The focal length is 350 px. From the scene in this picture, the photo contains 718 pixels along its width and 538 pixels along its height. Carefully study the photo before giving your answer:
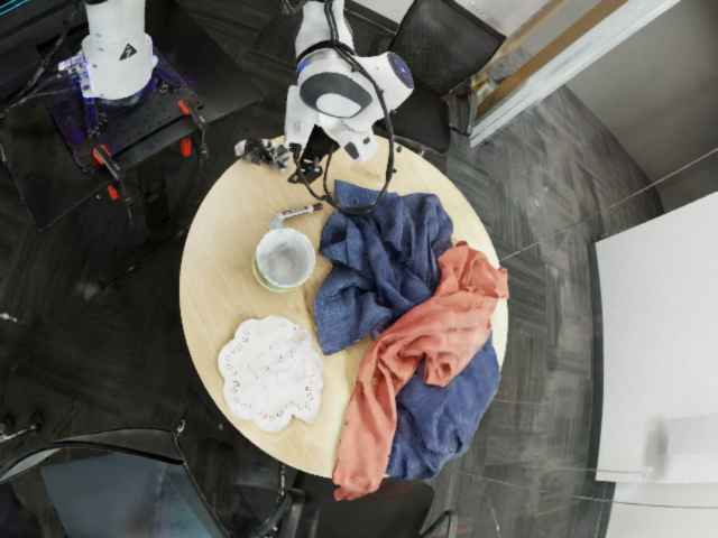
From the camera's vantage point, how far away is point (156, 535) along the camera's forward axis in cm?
63.6

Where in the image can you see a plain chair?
(149, 497)

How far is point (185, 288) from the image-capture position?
645 millimetres

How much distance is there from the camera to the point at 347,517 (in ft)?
2.805

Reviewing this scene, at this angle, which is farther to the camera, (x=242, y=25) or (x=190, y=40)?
(x=242, y=25)

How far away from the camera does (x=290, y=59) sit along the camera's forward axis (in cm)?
187.3

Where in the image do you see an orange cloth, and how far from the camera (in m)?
[458, 299], 0.814 m

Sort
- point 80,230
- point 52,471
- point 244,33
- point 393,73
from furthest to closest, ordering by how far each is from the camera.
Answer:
point 244,33
point 80,230
point 52,471
point 393,73

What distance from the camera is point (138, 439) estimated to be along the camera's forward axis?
0.551m

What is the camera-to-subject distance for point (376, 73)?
0.460 metres

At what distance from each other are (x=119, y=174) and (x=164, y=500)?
0.800 m

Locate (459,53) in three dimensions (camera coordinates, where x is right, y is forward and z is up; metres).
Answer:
(0.474, 1.402, 1.020)

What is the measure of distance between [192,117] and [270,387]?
60.2 centimetres

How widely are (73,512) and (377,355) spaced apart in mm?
934

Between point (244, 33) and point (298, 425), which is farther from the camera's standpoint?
point (244, 33)

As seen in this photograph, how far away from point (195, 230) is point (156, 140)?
0.702 feet

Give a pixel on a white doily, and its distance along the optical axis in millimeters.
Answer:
(256, 395), 640 millimeters

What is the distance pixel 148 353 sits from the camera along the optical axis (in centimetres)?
115.7

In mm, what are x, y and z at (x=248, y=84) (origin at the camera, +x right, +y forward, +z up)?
(-272, 755, 454)

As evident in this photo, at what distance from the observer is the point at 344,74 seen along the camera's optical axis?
0.442m

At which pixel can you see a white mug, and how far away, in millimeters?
(275,271), 733 millimeters
